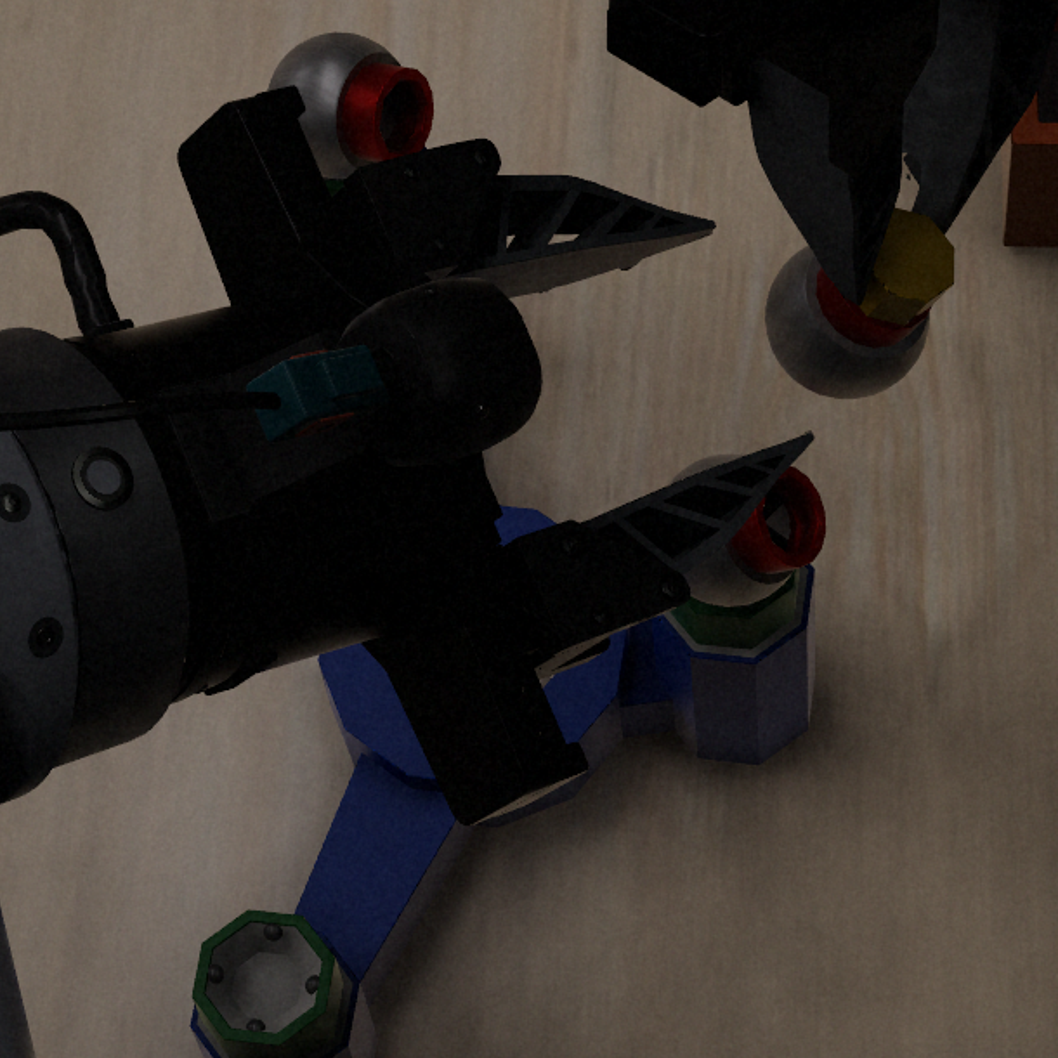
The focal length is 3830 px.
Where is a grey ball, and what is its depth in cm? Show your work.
Location: (826, 335)
Opposite edges: (767, 298), (911, 367)
Size in the image = √((911 - 767)² + (367 - 298)²) = 160 px
Physical size ≈ 3.3 cm
Distance from the camera = focal length × physical size / size in the image = 3830 × 3.3 / 160 = 79.0 cm
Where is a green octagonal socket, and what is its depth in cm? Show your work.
Location: (255, 1020)
Opposite edges: (222, 928), (314, 1050)
Size in the image = √((314 - 222)² + (1050 - 928)²) = 153 px
Physical size ≈ 3.4 cm
Distance from the camera = focal length × physical size / size in the image = 3830 × 3.4 / 153 = 85.1 cm
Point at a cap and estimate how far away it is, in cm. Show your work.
Location: (913, 287)
Opposite edges: (896, 322), (932, 220)
Size in the image = √((932 - 896)² + (322 - 220)²) = 108 px
Physical size ≈ 2.2 cm
Distance from the camera = focal length × physical size / size in the image = 3830 × 2.2 / 108 = 78.0 cm
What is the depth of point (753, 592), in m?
0.843
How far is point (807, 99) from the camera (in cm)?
71.3
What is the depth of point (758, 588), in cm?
84.3
